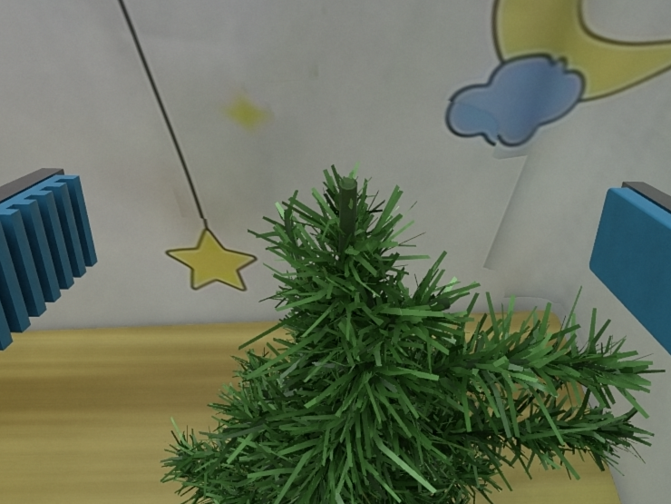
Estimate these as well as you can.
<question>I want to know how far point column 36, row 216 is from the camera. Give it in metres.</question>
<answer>0.072 metres</answer>
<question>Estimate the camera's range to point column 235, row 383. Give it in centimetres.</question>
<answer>51.6 centimetres</answer>
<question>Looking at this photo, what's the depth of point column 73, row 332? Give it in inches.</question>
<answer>21.9 inches</answer>
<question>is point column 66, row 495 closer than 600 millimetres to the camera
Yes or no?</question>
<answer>Yes</answer>
